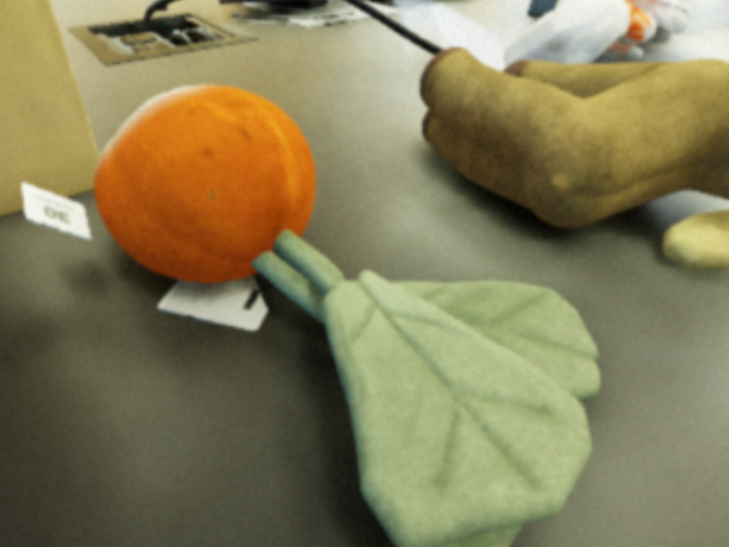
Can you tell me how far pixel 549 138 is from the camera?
0.675 ft

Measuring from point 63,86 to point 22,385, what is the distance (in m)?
0.147

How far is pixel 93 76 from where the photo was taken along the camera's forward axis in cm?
37.3

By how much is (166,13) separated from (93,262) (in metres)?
0.515

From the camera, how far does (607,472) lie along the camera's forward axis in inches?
5.01

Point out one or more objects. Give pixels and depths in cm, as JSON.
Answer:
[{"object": "brown plush toy", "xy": [528, 144], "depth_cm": 21.3}]

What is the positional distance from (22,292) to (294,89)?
275mm

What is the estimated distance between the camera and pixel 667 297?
7.83 inches

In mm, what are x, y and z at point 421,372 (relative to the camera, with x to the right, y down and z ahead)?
(12, 27, 110)

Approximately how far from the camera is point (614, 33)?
1.299ft

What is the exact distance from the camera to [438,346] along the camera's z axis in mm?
118

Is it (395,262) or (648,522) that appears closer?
(648,522)

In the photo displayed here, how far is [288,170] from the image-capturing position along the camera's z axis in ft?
0.493

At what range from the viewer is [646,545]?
0.365ft

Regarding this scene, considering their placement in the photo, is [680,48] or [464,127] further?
[680,48]

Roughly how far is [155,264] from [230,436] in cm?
6.8

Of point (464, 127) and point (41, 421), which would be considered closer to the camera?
point (41, 421)

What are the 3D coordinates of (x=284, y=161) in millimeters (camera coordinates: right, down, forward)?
(-30, -34, 149)
